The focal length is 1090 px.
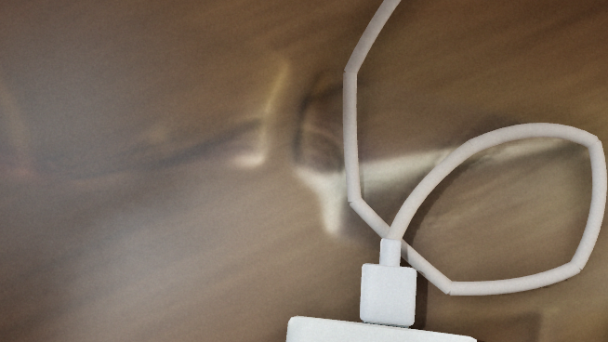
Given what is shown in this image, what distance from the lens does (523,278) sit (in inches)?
11.78

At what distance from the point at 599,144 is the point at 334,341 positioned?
0.09 meters

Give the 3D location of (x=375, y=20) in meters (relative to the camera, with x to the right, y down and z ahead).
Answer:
(0.019, -0.041, 0.295)

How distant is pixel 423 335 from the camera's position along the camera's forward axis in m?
0.28

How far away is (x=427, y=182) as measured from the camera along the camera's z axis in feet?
0.96

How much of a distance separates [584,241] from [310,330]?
0.08m

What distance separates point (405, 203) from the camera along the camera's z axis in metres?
0.29

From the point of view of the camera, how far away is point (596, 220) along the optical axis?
0.30 m

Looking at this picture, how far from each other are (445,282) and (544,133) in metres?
0.05

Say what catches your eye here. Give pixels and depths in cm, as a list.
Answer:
- white usb plug [392, 303]: 28.6 cm
- white charging cable [592, 140]: 29.9 cm

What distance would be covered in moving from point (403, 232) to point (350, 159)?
0.03 m

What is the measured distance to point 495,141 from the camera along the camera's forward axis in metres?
0.30

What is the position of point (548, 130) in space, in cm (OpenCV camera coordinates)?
(6.7, -1.1, 29.9)

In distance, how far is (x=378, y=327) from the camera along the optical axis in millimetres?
279

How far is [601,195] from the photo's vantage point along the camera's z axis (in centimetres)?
30.0
